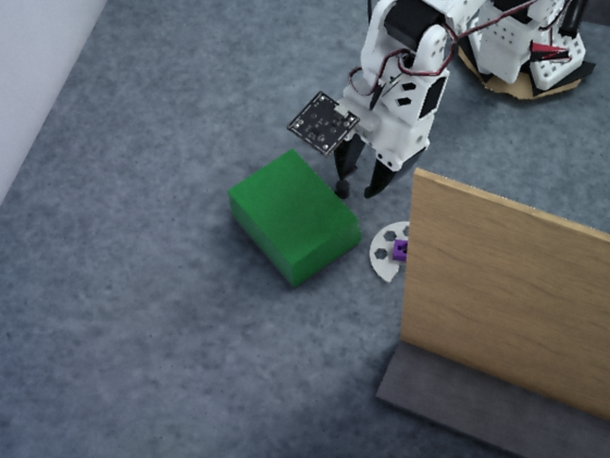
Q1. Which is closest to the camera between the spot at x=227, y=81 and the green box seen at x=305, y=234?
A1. The closer one is the green box seen at x=305, y=234.

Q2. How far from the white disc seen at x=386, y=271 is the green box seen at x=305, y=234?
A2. Around 8.1cm.

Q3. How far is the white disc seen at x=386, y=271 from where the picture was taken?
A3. Roughly 84.9cm from the viewpoint.

